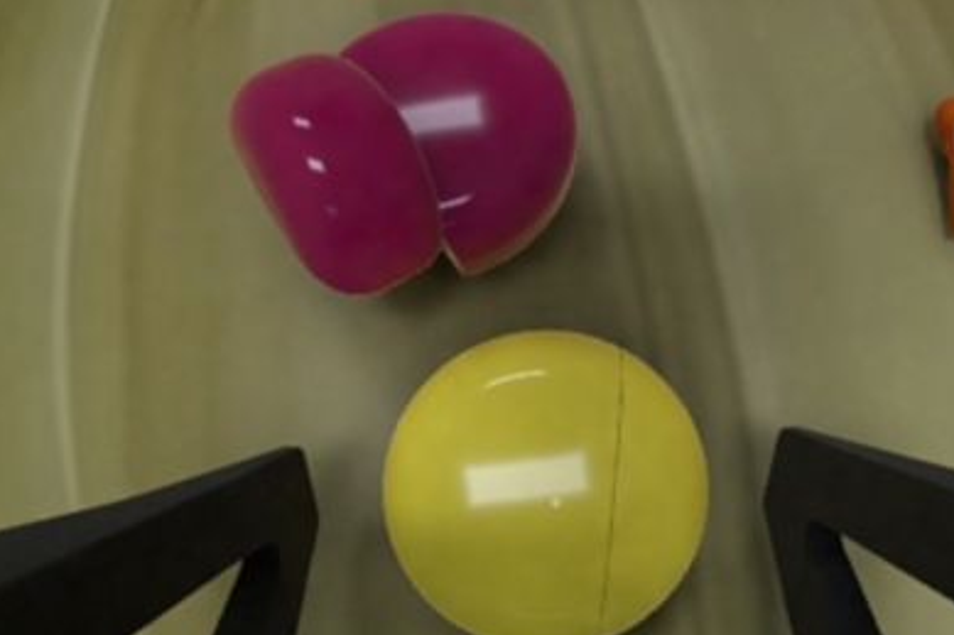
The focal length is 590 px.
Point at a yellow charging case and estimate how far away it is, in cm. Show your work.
Location: (587, 543)
Edges: (431, 376), (659, 604)
Size in the image = sqrt((659 - 431)^2 + (604 - 376)^2) = 322 px
Actual size: about 4.6 cm
Depth = focal length * actual size / size in the image = 590 * 4.6 / 322 = 8.4 cm
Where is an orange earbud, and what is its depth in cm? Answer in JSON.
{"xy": [952, 128], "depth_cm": 10.0}
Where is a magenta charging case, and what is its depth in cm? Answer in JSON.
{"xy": [391, 163], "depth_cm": 7.4}
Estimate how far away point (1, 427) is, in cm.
10.4
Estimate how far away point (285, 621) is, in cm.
6.9
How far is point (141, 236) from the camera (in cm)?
11.0
